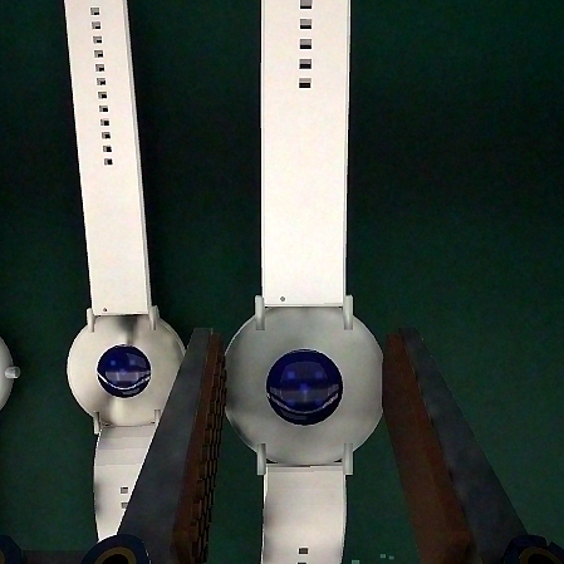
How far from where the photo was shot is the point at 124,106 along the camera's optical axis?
166 mm

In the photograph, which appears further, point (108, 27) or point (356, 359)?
point (108, 27)

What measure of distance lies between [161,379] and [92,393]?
26mm

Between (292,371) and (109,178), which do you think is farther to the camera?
(109,178)

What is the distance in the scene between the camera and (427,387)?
9.9 centimetres

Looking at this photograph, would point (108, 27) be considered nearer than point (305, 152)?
No

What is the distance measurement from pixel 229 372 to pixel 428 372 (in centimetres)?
5.0

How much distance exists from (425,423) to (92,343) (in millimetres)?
128

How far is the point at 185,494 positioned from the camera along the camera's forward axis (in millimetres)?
78

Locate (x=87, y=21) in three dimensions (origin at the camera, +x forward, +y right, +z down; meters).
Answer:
(0.163, -0.066, -0.088)

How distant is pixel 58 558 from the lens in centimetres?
6.8

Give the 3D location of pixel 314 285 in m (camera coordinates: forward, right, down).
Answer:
(0.121, 0.008, 0.001)

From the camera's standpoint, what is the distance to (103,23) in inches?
6.43

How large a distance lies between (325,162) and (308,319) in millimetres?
40

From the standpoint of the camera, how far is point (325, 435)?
12.2 cm

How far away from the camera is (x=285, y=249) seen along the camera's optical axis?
0.396 ft

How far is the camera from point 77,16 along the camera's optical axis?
0.535ft

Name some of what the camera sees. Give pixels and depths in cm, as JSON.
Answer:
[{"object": "white watch strap", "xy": [305, 137], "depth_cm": 11.8}]
